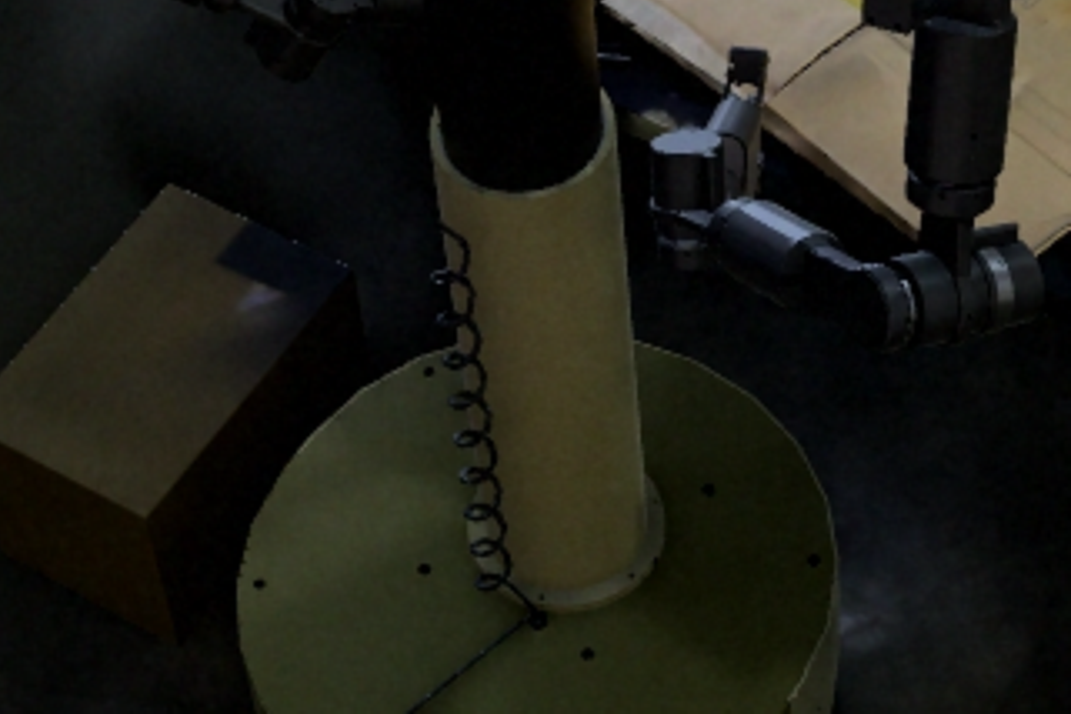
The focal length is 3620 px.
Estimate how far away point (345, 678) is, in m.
3.44
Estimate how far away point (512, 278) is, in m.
3.09
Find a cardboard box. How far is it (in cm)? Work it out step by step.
Pixel: (145, 488)
Endpoints: (46, 573), (280, 237)
Span in pixels = √((280 - 46)² + (573 - 237)²) = 409 px
Real span ≈ 44.9 cm
Distance = focal length · real span / span in pixels = 3620 · 44.9 / 409 = 397.4 cm
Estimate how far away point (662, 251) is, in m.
2.93
